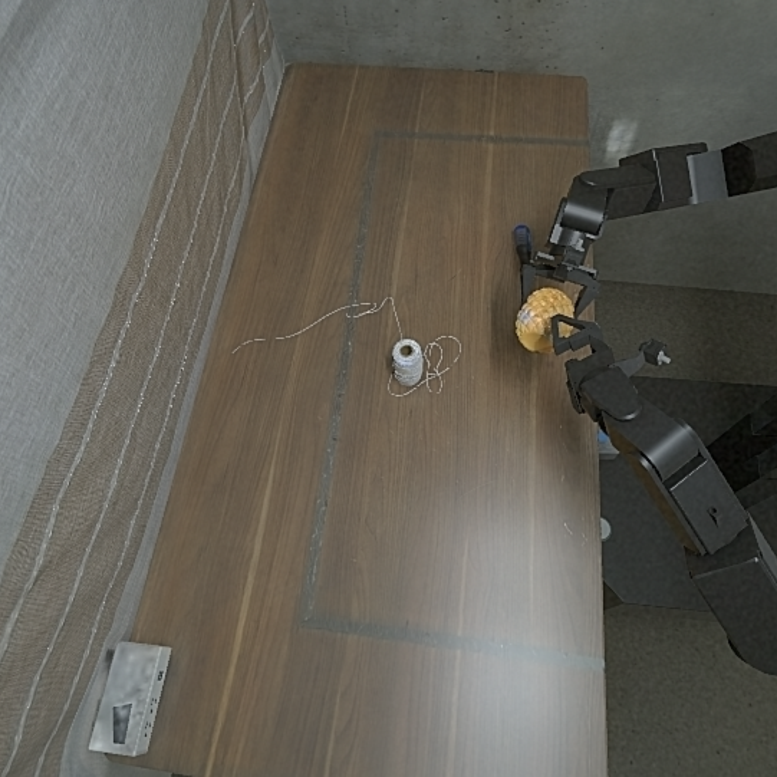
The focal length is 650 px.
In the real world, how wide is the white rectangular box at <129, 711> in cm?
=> To fit around the white rectangular box at <129, 711>, the fingers should spread 8.0 centimetres.
